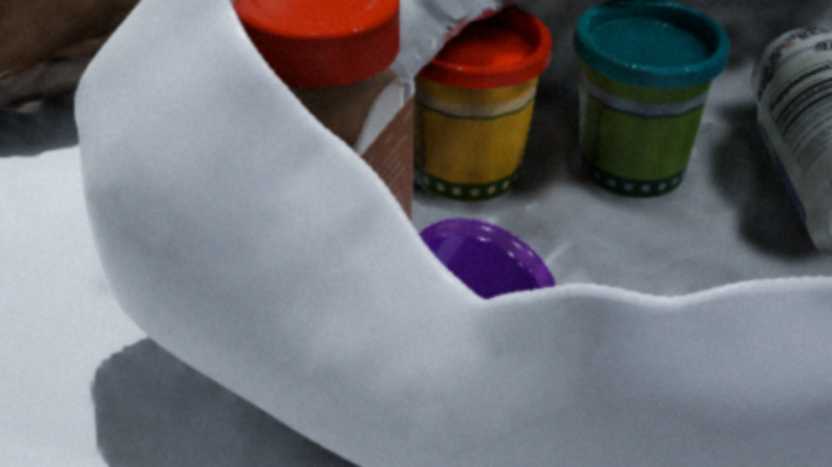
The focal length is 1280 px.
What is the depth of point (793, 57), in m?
0.45
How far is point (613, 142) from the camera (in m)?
0.43
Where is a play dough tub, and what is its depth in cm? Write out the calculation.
Pixel: (658, 121)
Endpoints: (579, 125), (695, 142)
Apparent span = √((695 - 579)² + (142 - 125)²) = 117 px
Real span ≈ 3.9 cm
Depth = focal length × real span / apparent span = 1280 × 3.9 / 117 = 42.7 cm
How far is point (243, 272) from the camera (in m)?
0.30
